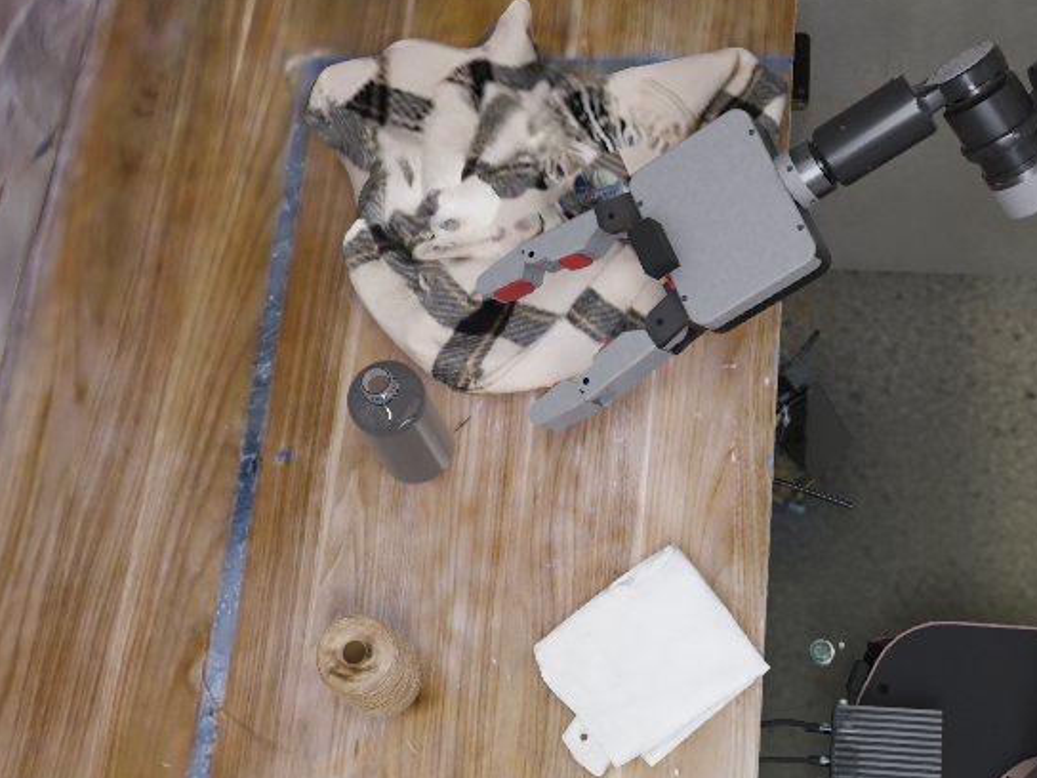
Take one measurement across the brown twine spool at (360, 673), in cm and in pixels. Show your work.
True size ~ 6.7 cm
Endpoints: (339, 695), (400, 635)
Size in pixels = sqrt((400 - 339)**2 + (695 - 635)**2) = 86 px
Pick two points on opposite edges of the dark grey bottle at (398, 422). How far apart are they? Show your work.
True size ~ 6.7 cm
Endpoints: (367, 443), (434, 399)
Size in pixels = sqrt((434 - 367)**2 + (443 - 399)**2) = 80 px
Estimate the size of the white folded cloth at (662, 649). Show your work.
True size ~ 16.2 cm
Endpoints: (569, 724), (722, 602)
Size in pixels = sqrt((722 - 569)**2 + (724 - 602)**2) = 196 px
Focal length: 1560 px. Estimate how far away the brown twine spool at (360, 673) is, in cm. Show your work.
Depth = focal length * true size / size in pixels = 1560 * 6.7 / 86 = 121.5 cm
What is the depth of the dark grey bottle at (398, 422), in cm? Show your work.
Depth = focal length * true size / size in pixels = 1560 * 6.7 / 80 = 130.7 cm
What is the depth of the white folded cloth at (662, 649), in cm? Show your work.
Depth = focal length * true size / size in pixels = 1560 * 16.2 / 196 = 128.9 cm
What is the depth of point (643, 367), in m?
1.233
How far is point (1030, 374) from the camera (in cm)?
227.5
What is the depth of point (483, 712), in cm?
130.8
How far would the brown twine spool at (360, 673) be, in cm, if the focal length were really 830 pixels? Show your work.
Depth = focal length * true size / size in pixels = 830 * 6.7 / 86 = 64.7 cm
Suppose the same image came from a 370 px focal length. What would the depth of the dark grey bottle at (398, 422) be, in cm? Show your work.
Depth = focal length * true size / size in pixels = 370 * 6.7 / 80 = 31.0 cm
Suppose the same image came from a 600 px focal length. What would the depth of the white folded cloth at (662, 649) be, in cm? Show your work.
Depth = focal length * true size / size in pixels = 600 * 16.2 / 196 = 49.6 cm
